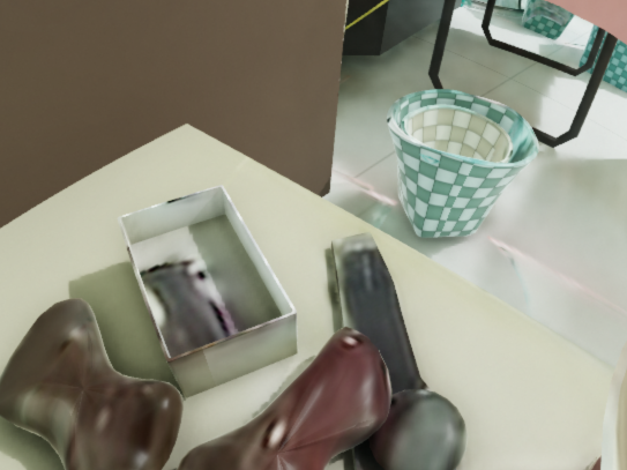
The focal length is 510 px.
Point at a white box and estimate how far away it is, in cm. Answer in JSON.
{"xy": [207, 261], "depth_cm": 22.1}
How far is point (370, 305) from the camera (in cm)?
22.3
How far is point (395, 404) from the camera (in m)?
0.182
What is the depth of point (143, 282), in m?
0.210
